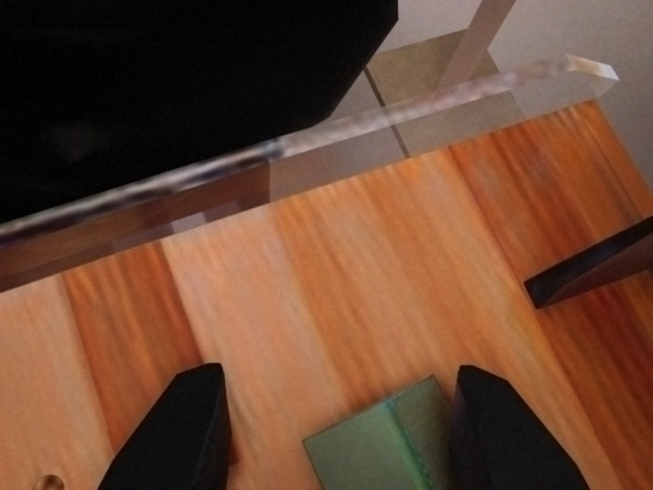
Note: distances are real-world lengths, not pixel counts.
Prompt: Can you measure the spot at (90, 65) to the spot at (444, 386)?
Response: I'd say 24.2 cm.

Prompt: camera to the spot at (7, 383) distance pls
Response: That's 15.0 cm.

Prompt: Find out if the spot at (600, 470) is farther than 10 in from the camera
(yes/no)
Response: no

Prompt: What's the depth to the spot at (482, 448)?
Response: 11.2 cm from the camera.

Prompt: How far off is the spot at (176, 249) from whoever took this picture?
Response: 16.7 cm from the camera.

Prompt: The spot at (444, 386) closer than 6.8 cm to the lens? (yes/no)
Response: no

